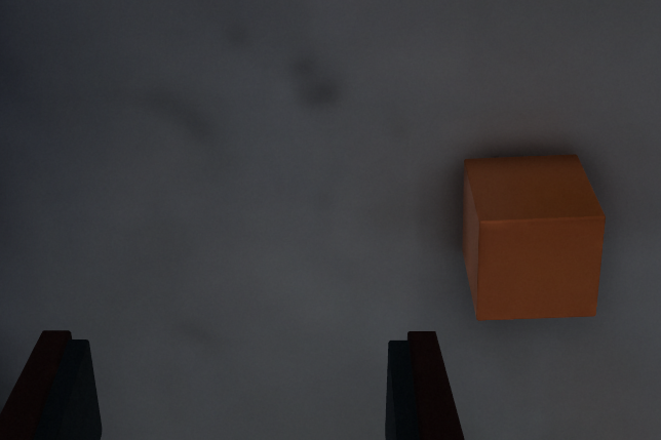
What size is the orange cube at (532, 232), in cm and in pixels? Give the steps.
Actual size ≈ 3.9 cm
Edge pixels: (530, 155), (536, 318)
Apparent size = sqrt((536 - 530)^2 + (318 - 155)^2) = 163 px
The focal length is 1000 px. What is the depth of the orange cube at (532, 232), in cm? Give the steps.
Depth = focal length * actual size / apparent size = 1000 * 3.9 / 163 = 23.9 cm
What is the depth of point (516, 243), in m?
0.222
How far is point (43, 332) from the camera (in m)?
0.153
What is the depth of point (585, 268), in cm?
22.5
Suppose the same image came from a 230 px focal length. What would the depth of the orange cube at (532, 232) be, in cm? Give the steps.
Depth = focal length * actual size / apparent size = 230 * 3.9 / 163 = 5.5 cm
